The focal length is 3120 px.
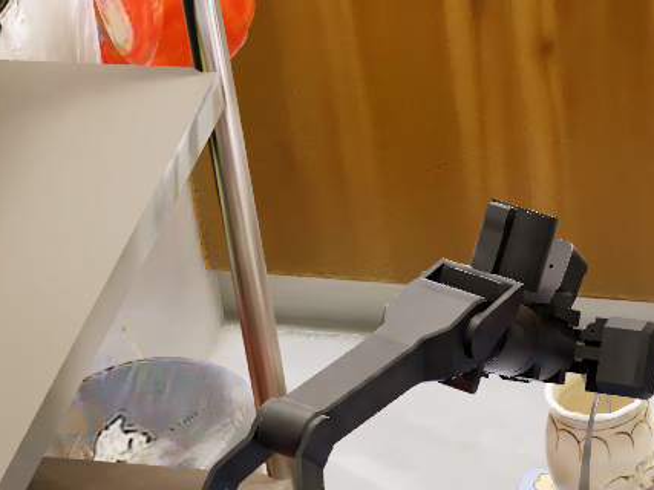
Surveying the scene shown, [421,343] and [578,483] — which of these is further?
[578,483]

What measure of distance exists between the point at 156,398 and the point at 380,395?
1126 millimetres

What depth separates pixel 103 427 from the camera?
3376 mm

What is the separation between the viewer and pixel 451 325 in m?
2.314

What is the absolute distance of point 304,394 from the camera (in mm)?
2243

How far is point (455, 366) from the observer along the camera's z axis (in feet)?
7.650

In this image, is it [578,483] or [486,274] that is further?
[578,483]

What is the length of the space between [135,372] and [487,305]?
1.060 metres

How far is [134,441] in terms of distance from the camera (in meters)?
3.402

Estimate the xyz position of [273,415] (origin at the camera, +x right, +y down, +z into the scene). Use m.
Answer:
(-0.038, 0.122, 2.222)

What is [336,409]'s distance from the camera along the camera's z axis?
2234 mm

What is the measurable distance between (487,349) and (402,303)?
74mm

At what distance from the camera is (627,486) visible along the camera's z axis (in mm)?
2644

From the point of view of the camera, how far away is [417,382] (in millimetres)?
2315

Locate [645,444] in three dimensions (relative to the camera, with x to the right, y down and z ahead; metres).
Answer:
(0.269, 0.169, 2.636)

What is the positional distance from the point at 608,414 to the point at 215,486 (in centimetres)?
48.7

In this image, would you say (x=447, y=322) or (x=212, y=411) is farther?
(x=212, y=411)
